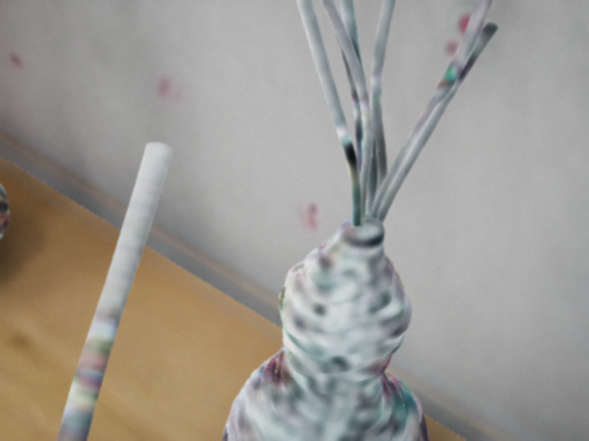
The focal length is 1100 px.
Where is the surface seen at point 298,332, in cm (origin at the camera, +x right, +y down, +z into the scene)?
(0.1, 2.9, 28.8)

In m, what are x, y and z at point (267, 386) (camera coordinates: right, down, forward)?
(-0.008, 0.047, 0.311)

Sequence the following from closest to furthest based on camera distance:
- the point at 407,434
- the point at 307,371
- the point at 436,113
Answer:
1. the point at 436,113
2. the point at 307,371
3. the point at 407,434

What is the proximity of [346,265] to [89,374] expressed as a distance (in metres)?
0.070

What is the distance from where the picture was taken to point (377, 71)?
0.925ft

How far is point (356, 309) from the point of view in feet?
0.922

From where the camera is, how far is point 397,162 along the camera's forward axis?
10.88 inches

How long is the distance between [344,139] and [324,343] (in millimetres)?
58

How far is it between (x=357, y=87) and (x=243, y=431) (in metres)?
0.107

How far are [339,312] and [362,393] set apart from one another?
0.097 ft

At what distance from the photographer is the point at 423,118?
0.896 ft

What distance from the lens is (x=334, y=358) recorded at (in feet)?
0.945

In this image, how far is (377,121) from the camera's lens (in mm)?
280

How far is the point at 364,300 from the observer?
282mm

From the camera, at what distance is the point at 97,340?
0.845 ft

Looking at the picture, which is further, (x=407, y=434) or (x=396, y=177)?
(x=407, y=434)

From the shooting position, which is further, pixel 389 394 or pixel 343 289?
pixel 389 394
